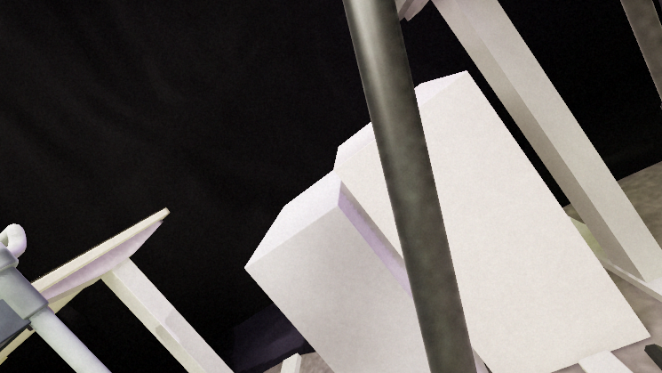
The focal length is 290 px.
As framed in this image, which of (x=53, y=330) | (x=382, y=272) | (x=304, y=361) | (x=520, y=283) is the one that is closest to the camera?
(x=53, y=330)

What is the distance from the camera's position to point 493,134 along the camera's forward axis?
1.810ft

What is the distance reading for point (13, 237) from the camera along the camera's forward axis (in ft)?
1.259

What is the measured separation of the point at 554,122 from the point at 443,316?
632 millimetres

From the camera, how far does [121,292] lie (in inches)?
28.63

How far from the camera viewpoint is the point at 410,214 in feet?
0.405

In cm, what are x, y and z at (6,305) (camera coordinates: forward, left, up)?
(32.8, 43.7, -16.1)

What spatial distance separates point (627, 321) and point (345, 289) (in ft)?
1.723

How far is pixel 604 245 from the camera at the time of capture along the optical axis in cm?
74.0

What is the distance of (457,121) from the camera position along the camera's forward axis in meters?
0.548

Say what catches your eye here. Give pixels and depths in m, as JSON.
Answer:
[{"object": "desk", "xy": [135, 295], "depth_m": 0.731}]

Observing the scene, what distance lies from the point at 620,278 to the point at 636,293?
0.050 meters

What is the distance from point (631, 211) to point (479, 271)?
0.308 m

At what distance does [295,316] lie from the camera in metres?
0.581

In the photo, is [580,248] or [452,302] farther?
[580,248]

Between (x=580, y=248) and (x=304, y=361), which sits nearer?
(x=580, y=248)

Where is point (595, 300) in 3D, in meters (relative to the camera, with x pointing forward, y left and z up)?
(0.623, -0.477, -0.213)

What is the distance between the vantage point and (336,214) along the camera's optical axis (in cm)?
51.5
